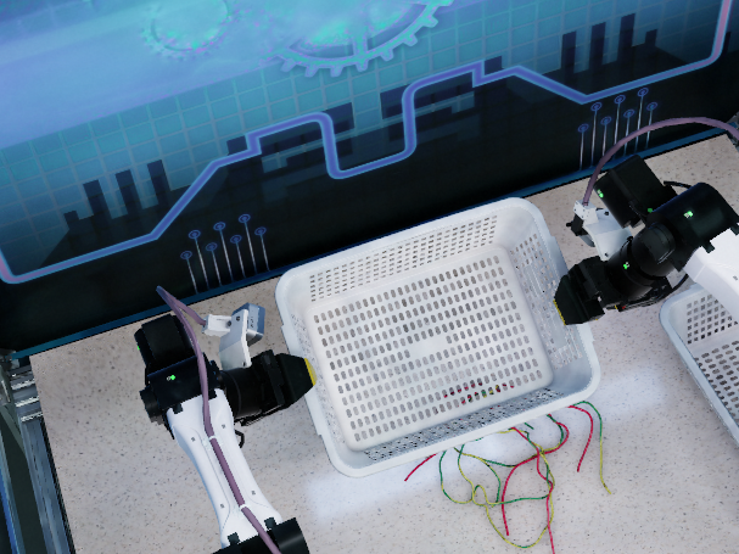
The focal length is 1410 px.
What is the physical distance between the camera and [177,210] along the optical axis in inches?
75.87

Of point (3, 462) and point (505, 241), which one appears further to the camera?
point (3, 462)

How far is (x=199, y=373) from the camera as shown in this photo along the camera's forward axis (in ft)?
4.87

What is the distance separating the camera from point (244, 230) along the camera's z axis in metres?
2.01

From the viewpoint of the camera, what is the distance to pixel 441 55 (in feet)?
6.13

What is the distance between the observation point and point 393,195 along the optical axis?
2066mm

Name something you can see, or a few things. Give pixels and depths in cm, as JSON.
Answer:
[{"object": "white basket", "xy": [297, 298], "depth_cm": 176.2}]

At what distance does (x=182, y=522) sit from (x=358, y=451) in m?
0.27

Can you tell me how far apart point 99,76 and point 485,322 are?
1.889ft

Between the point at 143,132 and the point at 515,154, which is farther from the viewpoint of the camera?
the point at 515,154

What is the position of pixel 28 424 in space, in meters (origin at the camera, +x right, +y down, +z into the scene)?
(-0.492, 0.213, 2.038)

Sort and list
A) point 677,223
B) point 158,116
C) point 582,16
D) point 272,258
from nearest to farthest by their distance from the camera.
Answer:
point 677,223
point 158,116
point 582,16
point 272,258

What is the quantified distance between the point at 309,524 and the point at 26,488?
1.09 m

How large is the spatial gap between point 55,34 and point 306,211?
20.62 inches

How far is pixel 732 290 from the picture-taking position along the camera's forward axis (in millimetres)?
1447

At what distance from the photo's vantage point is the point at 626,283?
1.60 metres

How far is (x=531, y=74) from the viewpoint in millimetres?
1960

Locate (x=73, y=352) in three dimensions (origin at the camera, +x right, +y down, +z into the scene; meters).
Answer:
(-0.425, 0.108, 2.029)
